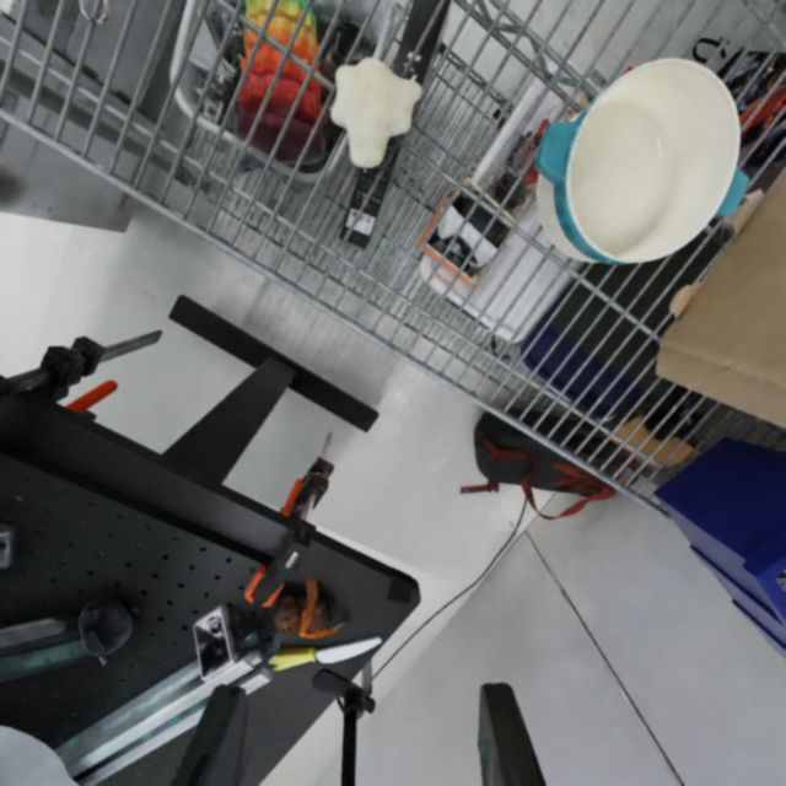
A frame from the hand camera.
Compared with the jaws, is the toy knife seen at 303,656 on the left or the right?
Answer: left
How far are the gripper fingertips from the cream plush toy seen at 373,90?
Answer: about 32.7 centimetres
Could you estimate how far the cream pot seen at 633,173 is from the camera?
Answer: about 29.9 centimetres
